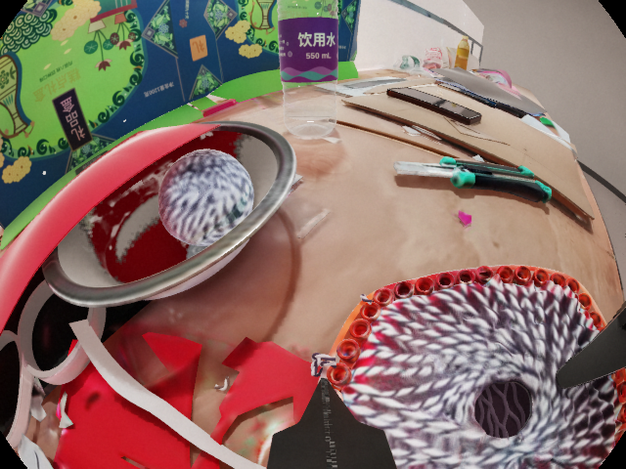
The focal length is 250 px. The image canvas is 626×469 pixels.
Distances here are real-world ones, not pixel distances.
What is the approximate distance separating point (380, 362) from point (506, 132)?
0.43 m

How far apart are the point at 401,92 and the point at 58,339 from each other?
522mm

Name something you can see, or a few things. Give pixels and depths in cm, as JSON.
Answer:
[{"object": "red card sheet", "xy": [78, 198], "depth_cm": 10.7}, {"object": "black phone", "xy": [468, 118], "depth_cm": 29.8}, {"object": "small ball", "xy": [197, 202], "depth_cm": 10.6}, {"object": "clear water bottle", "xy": [302, 21], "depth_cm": 17.4}, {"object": "cardboard sheet", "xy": [542, 148], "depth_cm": 29.8}, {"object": "plastic bag", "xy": [421, 70], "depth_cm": 66.2}]

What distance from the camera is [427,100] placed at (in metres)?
0.35

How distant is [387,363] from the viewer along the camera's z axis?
7.6 centimetres

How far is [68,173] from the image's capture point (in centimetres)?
23.6

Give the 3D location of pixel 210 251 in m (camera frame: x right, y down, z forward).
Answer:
(-0.036, 0.006, 0.086)

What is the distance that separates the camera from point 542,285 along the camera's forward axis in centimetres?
7.2

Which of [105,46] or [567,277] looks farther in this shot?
[105,46]

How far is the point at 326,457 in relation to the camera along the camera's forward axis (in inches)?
1.41

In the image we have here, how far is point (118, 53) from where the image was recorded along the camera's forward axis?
0.21m

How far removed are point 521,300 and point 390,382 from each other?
5.9 centimetres

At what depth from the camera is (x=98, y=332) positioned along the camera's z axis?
3.65 inches

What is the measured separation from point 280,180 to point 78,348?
0.13 meters

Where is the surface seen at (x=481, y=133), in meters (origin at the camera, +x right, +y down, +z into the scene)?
(0.234, -0.140, 0.279)

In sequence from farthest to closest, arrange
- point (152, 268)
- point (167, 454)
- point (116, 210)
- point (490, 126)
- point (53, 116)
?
1. point (490, 126)
2. point (53, 116)
3. point (116, 210)
4. point (152, 268)
5. point (167, 454)

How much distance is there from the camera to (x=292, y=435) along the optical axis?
42 mm

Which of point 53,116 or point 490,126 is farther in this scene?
point 490,126
